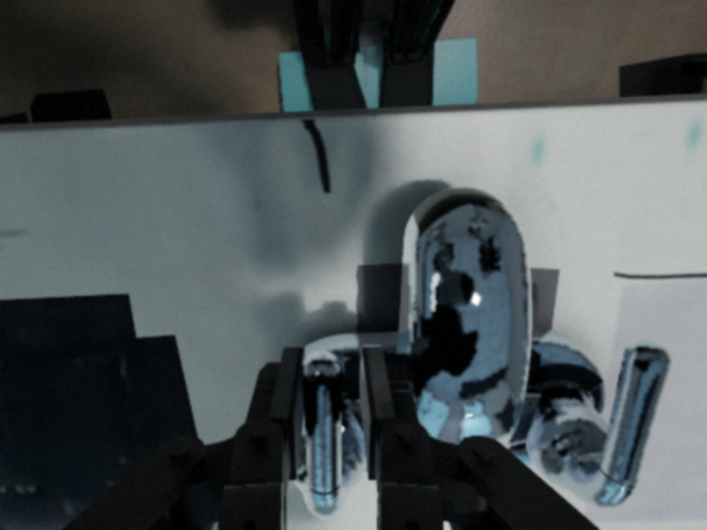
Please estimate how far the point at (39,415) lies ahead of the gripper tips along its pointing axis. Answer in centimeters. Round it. 5 centimeters
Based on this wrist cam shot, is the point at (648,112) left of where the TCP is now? no
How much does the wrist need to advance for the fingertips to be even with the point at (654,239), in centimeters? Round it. 5 centimeters
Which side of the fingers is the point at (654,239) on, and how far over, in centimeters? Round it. right 13 centimeters
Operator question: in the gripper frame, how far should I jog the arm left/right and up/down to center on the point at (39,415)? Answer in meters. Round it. left 0.14 meters and down 0.06 meters
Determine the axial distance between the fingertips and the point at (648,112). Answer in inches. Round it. 2 inches
